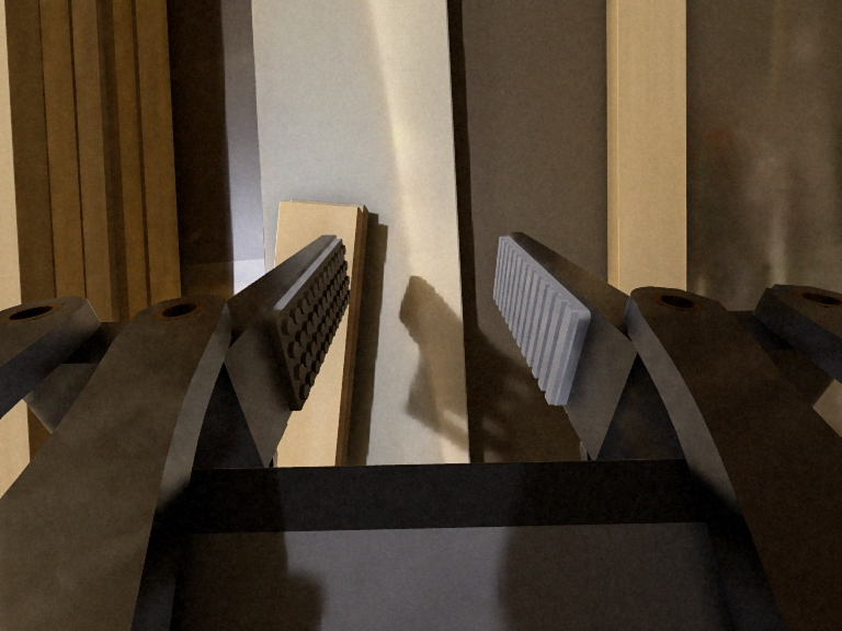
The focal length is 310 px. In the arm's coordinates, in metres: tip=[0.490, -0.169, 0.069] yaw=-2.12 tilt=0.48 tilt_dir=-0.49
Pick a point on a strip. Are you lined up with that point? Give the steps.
Strip: at (101, 291)
Spot straight below the gripper: (424, 280)
Error right in the picture ≈ -0.132 m
Error up in the picture ≈ -0.005 m
Picture right, in the arm's axes = (cos(yaw), sin(yaw)) = (cos(-2.12), sin(-2.12)) = (-0.522, -0.853)
Picture up, in the arm's axes = (-sin(yaw), cos(yaw)) = (0.853, -0.522)
Move = error right * picture right + error up * picture up = -0.132 * (-0.522, -0.853) + (-0.005) * (0.853, -0.522) = (0.065, 0.115) m
Target = tip + move = (0.490, -0.169) + (0.065, 0.115) = (0.555, -0.054) m
Distance to move = sqrt(0.065^2 + 0.115^2) = 0.132 m
Lined up (within 0.02 m)? 0.132 >= 0.02, so no
